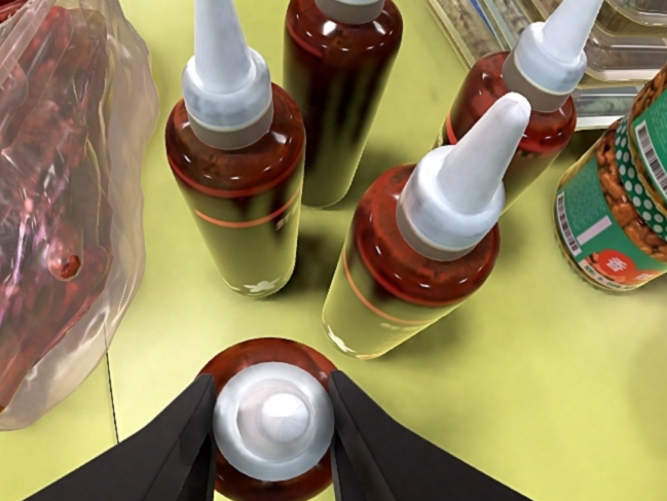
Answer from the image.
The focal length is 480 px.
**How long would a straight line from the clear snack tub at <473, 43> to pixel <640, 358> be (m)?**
0.265 m.

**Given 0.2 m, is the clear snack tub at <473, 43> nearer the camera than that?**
No.

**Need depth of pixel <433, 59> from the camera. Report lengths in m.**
0.369 m.

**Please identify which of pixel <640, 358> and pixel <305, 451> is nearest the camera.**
Pixel <305, 451>.

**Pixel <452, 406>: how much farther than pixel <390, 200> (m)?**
0.131 m.

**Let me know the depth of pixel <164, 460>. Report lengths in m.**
0.063 m.

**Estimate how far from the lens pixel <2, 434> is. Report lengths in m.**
0.242 m.

